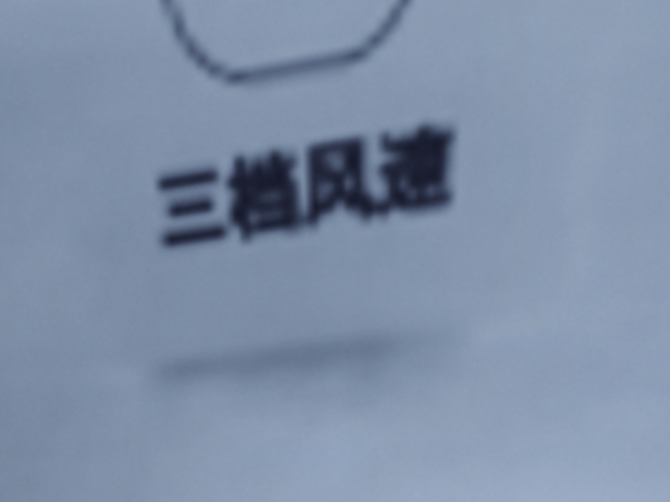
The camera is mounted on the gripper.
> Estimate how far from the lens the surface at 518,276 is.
The surface at 518,276 has a depth from the camera of 1.3in.
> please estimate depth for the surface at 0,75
The scene depth at the surface at 0,75 is 1.3in.
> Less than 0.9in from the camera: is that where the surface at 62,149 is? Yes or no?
no
